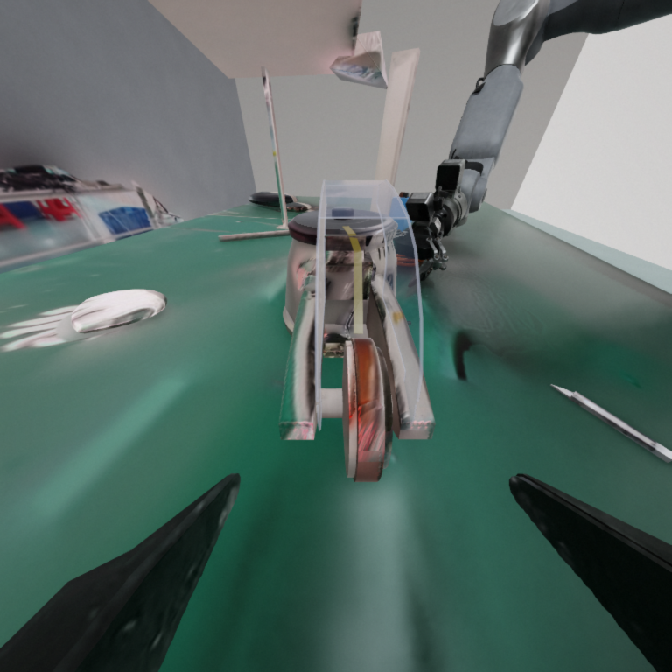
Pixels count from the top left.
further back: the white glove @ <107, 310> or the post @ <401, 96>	the post
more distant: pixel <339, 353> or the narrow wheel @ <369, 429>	pixel <339, 353>
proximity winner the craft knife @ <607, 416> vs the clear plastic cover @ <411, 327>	the clear plastic cover
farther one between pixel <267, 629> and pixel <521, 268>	pixel <521, 268>
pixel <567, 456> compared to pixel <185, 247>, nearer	pixel <567, 456>
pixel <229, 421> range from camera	0.202 metres
